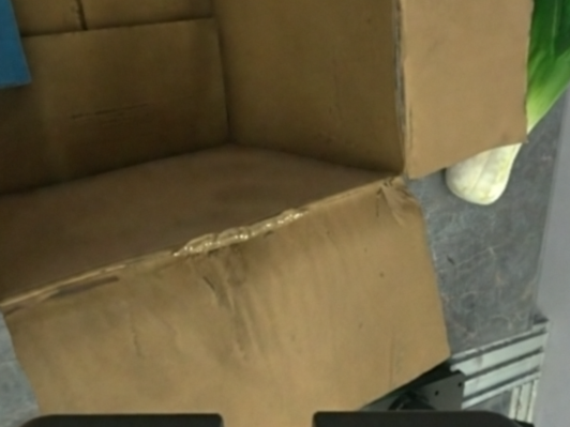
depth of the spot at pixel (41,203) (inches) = 11.0
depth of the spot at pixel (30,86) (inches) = 11.7
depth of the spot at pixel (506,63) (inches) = 10.5
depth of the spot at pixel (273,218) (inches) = 8.2
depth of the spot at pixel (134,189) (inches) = 11.0
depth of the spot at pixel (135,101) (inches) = 13.2
